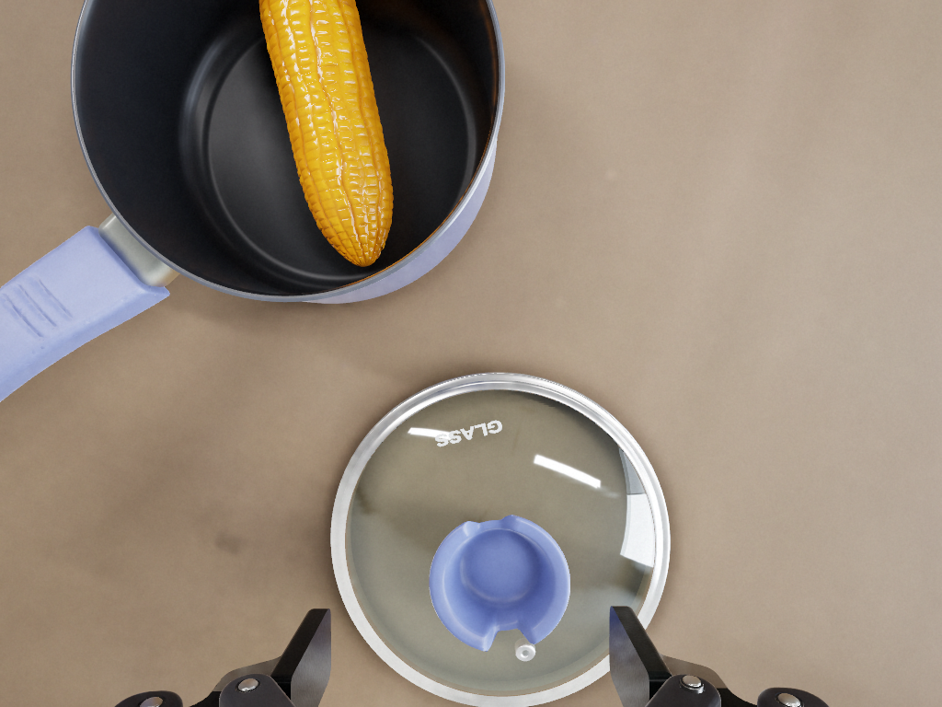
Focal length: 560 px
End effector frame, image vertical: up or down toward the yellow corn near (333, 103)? up
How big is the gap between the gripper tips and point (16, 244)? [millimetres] 312 mm
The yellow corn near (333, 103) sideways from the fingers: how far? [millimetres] left 62 mm
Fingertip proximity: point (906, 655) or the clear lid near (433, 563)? the clear lid near (433, 563)
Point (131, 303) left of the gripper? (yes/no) yes
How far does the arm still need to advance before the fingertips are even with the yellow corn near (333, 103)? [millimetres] 75 mm
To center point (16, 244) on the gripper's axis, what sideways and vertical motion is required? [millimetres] left 247 mm, up 143 mm
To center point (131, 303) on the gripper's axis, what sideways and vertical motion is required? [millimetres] left 140 mm, up 106 mm
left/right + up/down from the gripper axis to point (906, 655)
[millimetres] right 228 mm, down 74 mm
